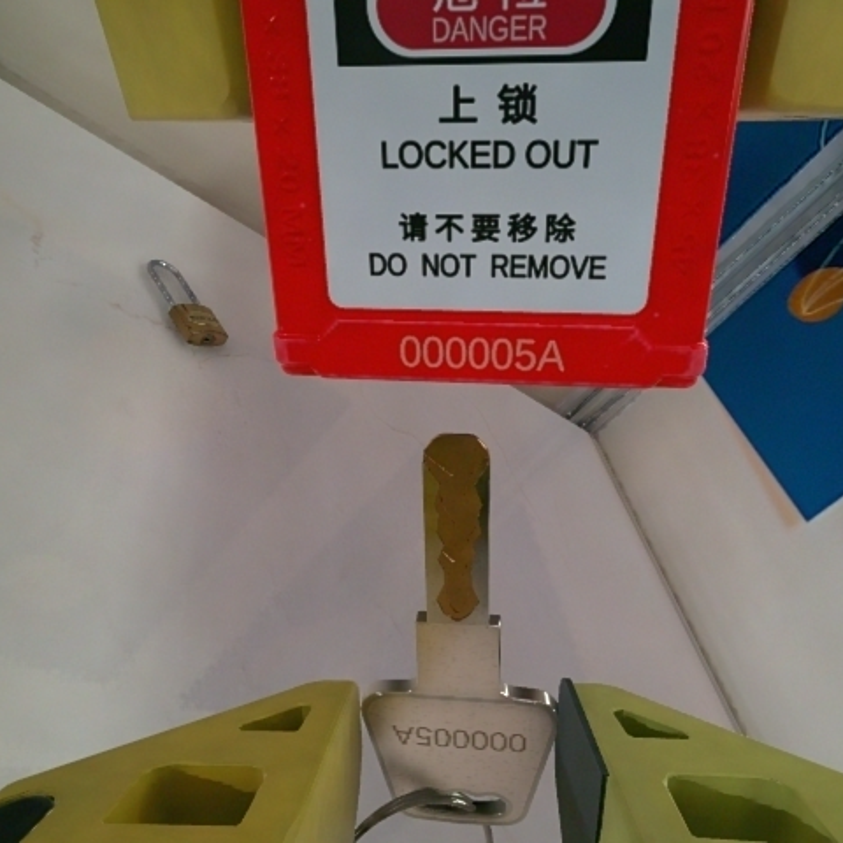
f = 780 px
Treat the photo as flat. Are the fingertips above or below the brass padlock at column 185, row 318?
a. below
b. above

a

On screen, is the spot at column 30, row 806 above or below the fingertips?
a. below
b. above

a

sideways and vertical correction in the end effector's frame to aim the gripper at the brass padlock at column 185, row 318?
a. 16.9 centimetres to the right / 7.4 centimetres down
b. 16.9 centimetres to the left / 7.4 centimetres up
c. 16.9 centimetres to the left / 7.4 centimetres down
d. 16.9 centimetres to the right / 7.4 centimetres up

c

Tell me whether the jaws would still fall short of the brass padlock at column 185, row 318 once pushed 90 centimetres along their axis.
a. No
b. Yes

a

